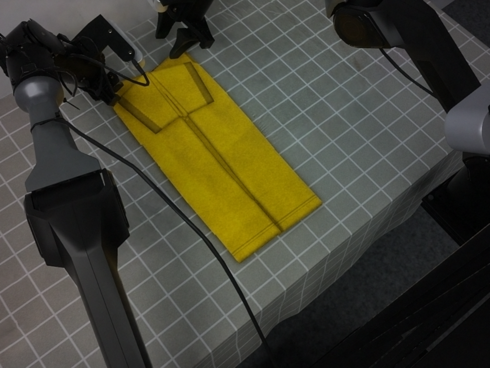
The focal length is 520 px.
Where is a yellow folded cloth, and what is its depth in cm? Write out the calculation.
Pixel: (229, 165)
Edge pixels: (172, 184), (249, 119)
Apparent span = sqrt((249 - 172)^2 + (184 - 119)^2) = 101 px
Real span ≈ 17.9 cm
Depth = focal length * real span / apparent span = 520 * 17.9 / 101 = 92.2 cm
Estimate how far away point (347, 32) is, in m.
0.697
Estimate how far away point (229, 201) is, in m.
0.836
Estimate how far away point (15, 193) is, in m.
0.835
